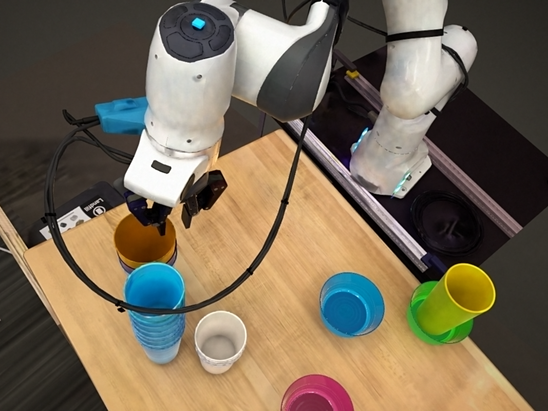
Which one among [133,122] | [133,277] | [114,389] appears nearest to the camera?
[133,122]

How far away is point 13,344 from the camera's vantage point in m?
1.709

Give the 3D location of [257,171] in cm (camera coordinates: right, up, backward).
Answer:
(-3.5, 7.3, -107.2)

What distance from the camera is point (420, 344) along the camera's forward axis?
917mm

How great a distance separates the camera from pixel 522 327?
2042 mm

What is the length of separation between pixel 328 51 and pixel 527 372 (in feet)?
6.126

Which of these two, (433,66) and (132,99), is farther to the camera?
(433,66)

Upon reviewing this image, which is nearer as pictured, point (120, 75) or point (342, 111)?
point (342, 111)

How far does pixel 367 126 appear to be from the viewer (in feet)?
4.388

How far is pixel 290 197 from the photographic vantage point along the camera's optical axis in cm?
105.0

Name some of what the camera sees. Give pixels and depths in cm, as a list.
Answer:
- yellow tumbler (468, 278): 86.6 cm
- blue bowl (358, 309): 93.2 cm
- white cup (216, 334): 83.4 cm
- yellow-green tumbler (434, 311): 86.3 cm

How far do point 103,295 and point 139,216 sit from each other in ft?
0.383

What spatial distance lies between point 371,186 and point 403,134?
187 mm

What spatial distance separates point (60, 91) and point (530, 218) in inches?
80.29

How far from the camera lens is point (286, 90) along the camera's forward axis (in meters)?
0.526

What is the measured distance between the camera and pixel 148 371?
32.44 inches

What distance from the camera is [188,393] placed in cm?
81.5

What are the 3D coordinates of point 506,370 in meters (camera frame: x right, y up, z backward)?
(0.906, -0.643, -1.930)
